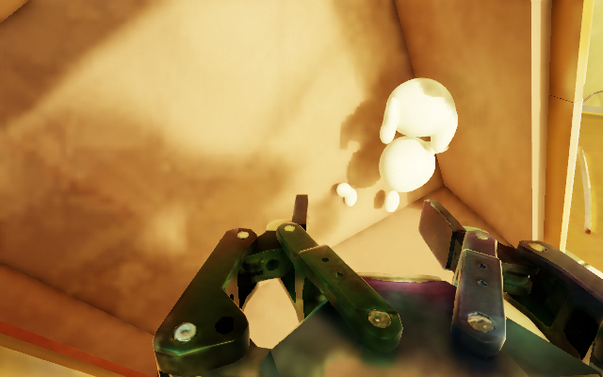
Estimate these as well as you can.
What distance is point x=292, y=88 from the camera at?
I'd say 22.3 centimetres.
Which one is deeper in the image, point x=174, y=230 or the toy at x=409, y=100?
Farther: point x=174, y=230
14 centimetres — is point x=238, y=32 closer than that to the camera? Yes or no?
no
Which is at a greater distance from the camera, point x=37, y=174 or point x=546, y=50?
It's point x=37, y=174.
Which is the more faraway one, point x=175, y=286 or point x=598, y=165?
Point x=598, y=165 is more distant.
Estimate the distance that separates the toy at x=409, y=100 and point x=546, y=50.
It comes to 6.9 centimetres.
